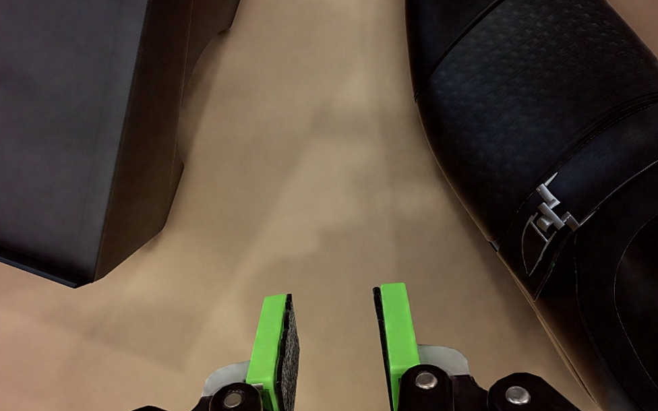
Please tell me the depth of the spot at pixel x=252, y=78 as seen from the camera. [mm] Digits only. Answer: 269
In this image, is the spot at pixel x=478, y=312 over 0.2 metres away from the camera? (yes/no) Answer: yes
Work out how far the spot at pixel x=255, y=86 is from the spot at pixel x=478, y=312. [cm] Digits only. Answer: 16.9
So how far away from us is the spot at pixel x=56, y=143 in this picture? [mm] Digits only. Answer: 196
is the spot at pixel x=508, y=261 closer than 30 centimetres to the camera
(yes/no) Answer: yes
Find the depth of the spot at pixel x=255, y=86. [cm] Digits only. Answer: 26.9
